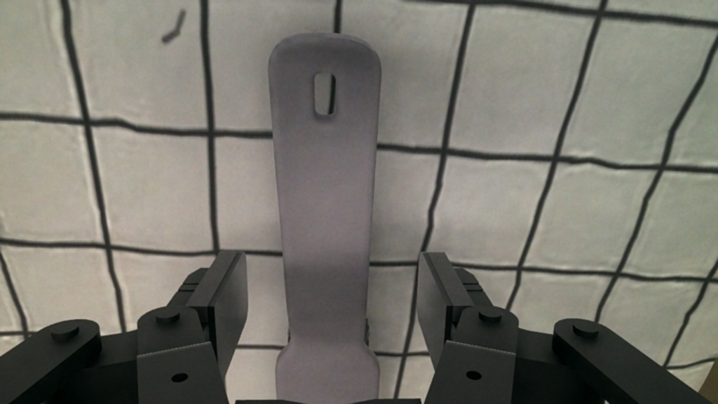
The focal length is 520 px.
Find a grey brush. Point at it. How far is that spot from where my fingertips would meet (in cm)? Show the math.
Where the fingertips would meet: pixel (332, 286), depth ~ 15.3 cm
Grey brush: pixel (323, 229), depth ~ 13.7 cm
Forward = object depth - fingertip depth = 13.7 - 15.3 = -1.6 cm
Right of the fingertips ~ -0.2 cm
Down from the fingertips ~ -1.8 cm
Straight-line distance = sqrt(forward**2 + right**2 + down**2) = sqrt((-1.6)**2 + (-0.2)**2 + (-1.8)**2) = 2.4 cm
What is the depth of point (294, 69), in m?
0.112
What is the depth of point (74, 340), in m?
0.100
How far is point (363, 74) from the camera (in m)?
0.112
